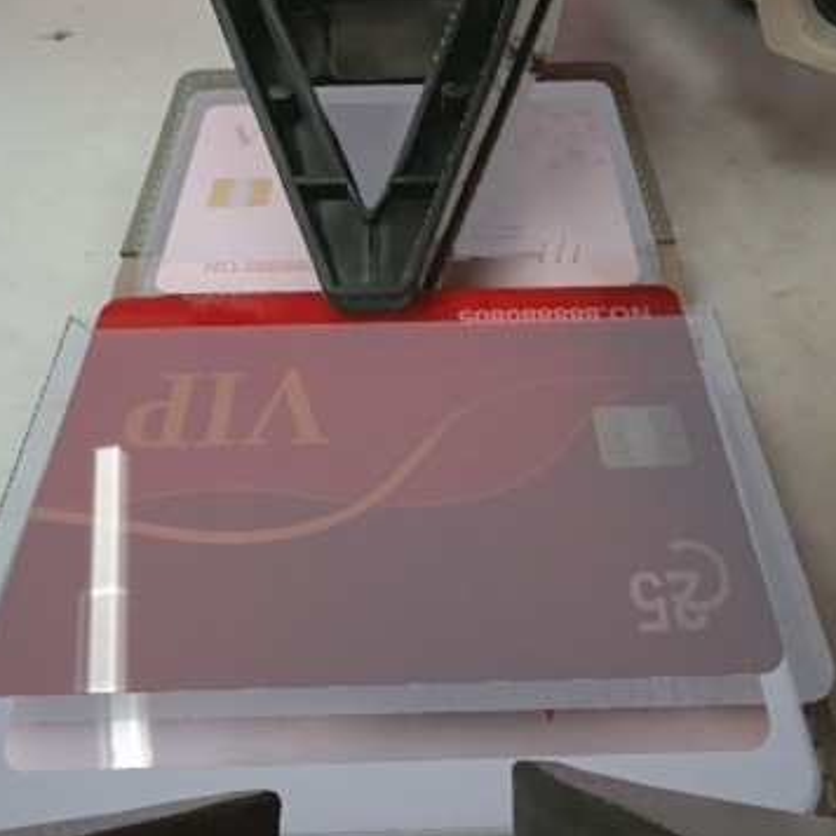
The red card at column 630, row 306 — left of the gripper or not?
Nope
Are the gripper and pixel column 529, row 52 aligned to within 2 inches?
Nope
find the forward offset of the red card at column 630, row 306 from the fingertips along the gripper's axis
1.7 centimetres
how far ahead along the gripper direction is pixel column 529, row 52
2.5 centimetres
